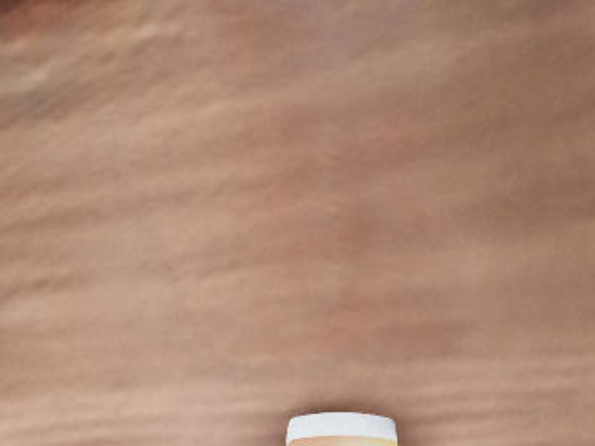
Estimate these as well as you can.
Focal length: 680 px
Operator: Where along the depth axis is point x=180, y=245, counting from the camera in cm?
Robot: The range from the camera to point x=180, y=245 is 17.7 cm.
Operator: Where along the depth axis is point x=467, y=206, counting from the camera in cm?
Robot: The range from the camera to point x=467, y=206 is 17.4 cm.
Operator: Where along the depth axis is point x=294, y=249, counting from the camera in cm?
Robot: The range from the camera to point x=294, y=249 is 17.6 cm.
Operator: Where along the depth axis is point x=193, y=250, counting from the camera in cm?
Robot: The range from the camera to point x=193, y=250 is 17.7 cm.
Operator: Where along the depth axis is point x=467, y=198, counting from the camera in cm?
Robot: The range from the camera to point x=467, y=198 is 17.4 cm.
